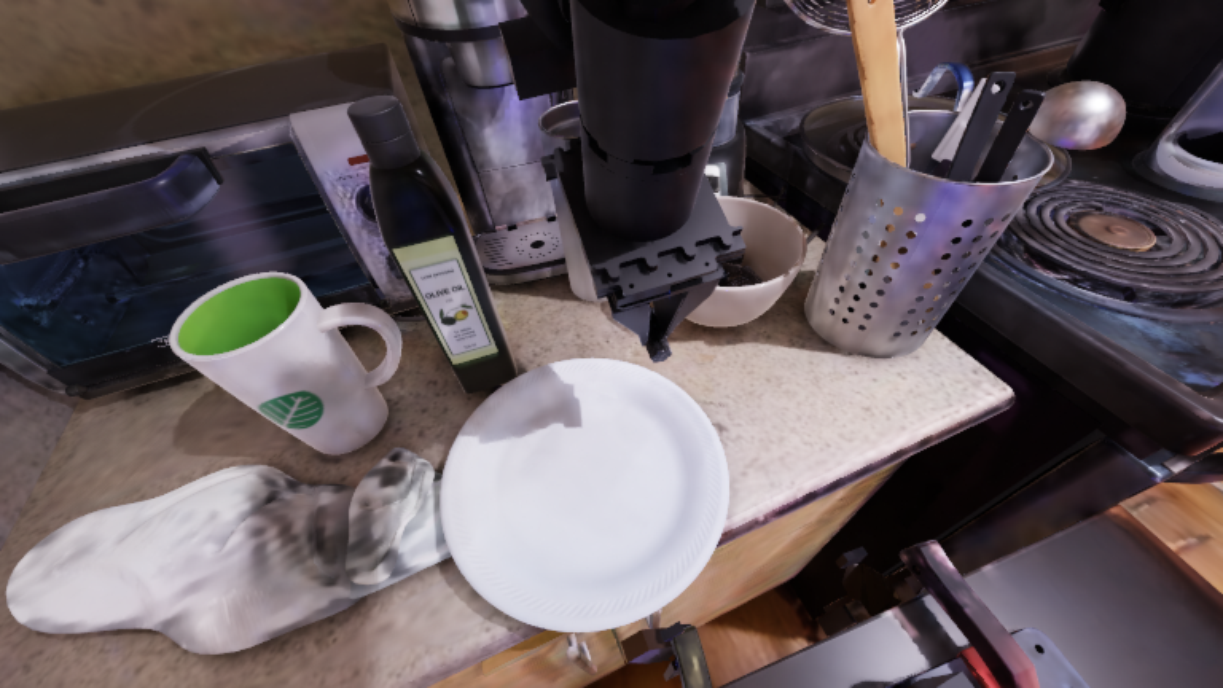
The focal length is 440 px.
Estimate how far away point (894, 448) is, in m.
0.359
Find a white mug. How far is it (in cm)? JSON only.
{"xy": [289, 365], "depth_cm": 29.9}
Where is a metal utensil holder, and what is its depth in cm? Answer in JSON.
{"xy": [871, 177], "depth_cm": 32.5}
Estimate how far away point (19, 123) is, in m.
0.397
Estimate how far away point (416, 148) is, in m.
0.277
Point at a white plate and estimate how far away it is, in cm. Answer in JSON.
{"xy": [578, 484], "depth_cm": 34.7}
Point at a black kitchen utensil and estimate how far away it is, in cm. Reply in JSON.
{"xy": [980, 112], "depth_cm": 29.6}
